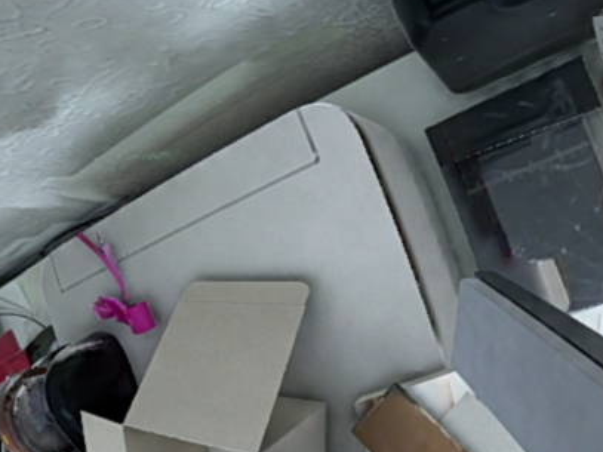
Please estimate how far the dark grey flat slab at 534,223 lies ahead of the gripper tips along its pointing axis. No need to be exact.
About 29 centimetres
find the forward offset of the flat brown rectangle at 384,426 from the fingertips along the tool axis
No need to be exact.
About 20 centimetres
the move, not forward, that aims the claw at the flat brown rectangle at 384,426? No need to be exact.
Right: 11 centimetres; down: 16 centimetres
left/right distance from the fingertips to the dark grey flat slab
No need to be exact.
Right: 27 centimetres
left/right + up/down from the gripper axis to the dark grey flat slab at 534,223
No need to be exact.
Right: 27 centimetres; down: 4 centimetres
